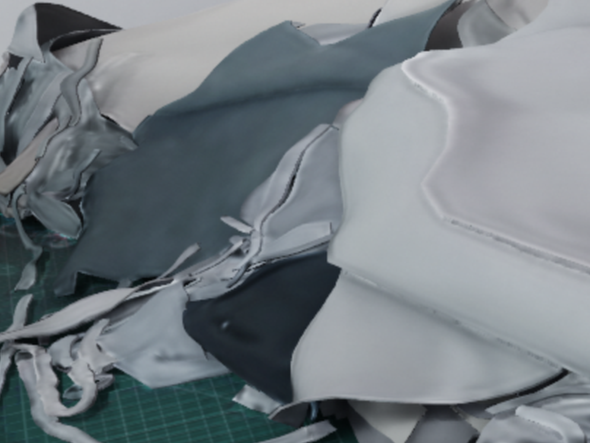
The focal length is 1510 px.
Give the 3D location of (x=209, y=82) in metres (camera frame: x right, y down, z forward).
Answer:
(-0.058, -0.095, 1.036)

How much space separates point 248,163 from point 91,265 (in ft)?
0.386

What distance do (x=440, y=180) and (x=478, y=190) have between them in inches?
0.78

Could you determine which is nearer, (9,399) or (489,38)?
(9,399)

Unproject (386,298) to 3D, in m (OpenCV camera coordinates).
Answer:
(0.046, 0.039, 0.755)

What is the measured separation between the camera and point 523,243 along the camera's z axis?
0.730m

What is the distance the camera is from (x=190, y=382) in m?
0.815

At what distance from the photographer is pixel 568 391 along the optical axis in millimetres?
717

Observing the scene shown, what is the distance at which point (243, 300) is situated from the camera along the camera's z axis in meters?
0.809

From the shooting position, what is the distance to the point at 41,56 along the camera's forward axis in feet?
3.464

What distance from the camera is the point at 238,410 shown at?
0.783 meters

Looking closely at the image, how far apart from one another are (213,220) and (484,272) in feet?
0.824

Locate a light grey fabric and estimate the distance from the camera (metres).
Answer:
(453, 208), 0.750 metres

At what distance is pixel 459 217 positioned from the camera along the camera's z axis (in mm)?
746

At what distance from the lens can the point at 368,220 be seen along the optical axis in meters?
0.768

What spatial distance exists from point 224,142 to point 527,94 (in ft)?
0.805

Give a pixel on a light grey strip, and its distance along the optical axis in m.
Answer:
(97, 309), 0.885 m
